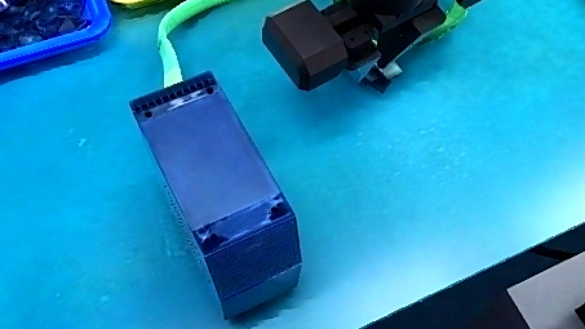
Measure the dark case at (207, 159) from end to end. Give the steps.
True size ≈ 16.5 cm
Endpoints: (171, 84), (273, 296)
Size in the image = √((273 − 171)² + (296 − 84)²) = 235 px
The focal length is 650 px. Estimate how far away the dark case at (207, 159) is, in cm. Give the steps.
Distance from the camera = focal length × true size / size in the image = 650 × 16.5 / 235 = 45.6 cm
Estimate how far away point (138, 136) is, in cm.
55.5
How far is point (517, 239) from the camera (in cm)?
54.0
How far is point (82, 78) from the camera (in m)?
0.574
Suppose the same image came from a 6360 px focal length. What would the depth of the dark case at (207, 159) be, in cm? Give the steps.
Distance from the camera = focal length × true size / size in the image = 6360 × 16.5 / 235 = 446.6 cm
